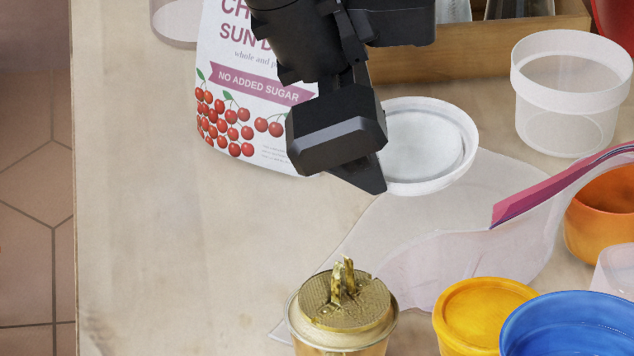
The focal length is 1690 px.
**Question:** Estimate how far the gold disc at column 355, row 311 lies from the gold cup at column 370, row 350 in the physical scene. Tell me briefly.
**Answer:** Best guess: 2.7 cm.

**Question:** The gold disc at column 355, row 311: less than 55 cm from camera?
**Answer:** No

**Question:** From the camera, how far is the frosted round tub at column 573, row 87? Tell me briefly.
**Answer:** 135.8 cm or so.

